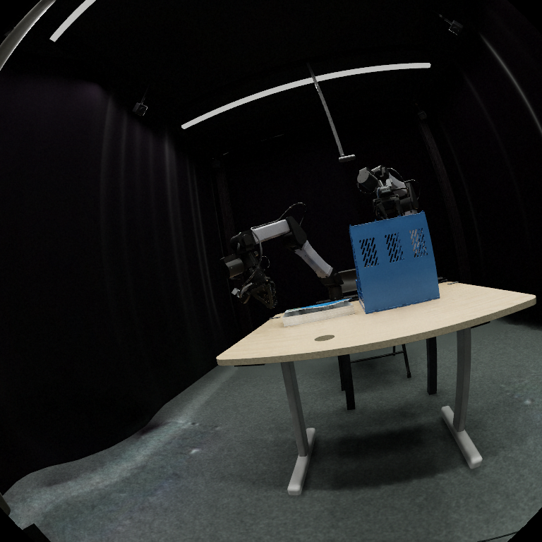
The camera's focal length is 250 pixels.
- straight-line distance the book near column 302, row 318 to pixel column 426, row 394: 87.4 centimetres
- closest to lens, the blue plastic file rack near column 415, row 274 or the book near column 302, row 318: The blue plastic file rack
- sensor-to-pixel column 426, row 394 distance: 98.7 centimetres
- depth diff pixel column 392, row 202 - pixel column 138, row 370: -28.9 centimetres
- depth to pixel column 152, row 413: 104.7 centimetres
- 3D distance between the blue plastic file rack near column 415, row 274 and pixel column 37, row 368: 139.2 centimetres
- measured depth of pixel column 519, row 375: 72.6 centimetres
